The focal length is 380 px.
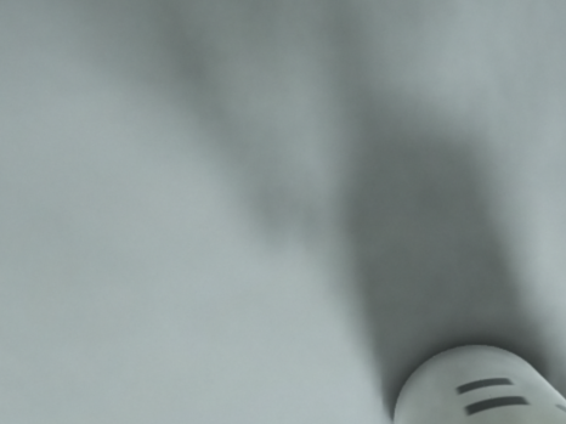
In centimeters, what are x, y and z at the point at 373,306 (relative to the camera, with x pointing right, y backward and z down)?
(4.6, -17.6, 4.8)

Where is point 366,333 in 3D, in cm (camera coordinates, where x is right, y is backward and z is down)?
(4.3, -17.7, 6.2)

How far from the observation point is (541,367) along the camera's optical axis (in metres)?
0.15

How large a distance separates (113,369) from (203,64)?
5.99 inches

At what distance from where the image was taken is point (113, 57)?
0.21 m

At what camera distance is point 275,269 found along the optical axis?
190mm

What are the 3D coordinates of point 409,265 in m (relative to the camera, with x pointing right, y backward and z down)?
(0.063, -0.172, 0.027)

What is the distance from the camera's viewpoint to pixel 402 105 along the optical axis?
177 millimetres

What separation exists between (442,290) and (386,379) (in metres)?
0.05

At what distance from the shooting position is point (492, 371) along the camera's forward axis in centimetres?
12.8

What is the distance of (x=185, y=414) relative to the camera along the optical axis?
20.0cm

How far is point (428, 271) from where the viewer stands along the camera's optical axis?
170mm

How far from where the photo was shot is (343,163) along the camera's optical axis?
183 mm

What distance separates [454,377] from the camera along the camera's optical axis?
0.439 ft
